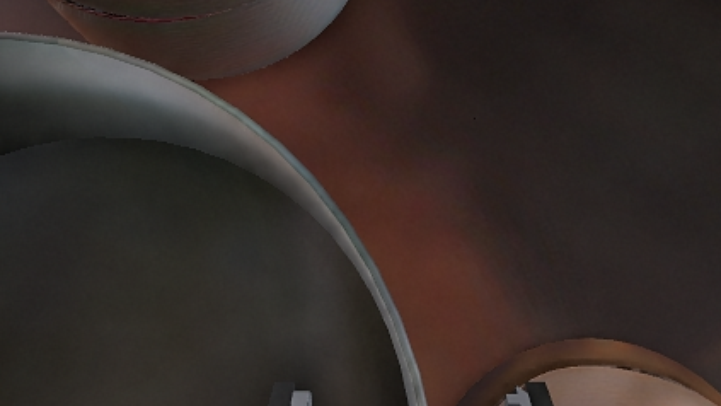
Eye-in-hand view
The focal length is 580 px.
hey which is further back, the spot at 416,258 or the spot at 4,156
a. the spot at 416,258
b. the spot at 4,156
a

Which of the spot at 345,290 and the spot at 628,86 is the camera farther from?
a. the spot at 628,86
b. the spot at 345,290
a

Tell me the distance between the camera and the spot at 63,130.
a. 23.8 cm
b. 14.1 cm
b

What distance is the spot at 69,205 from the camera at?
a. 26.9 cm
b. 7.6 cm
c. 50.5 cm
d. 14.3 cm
d

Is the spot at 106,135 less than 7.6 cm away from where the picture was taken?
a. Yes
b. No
b

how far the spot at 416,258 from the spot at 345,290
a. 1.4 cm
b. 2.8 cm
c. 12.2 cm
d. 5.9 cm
c

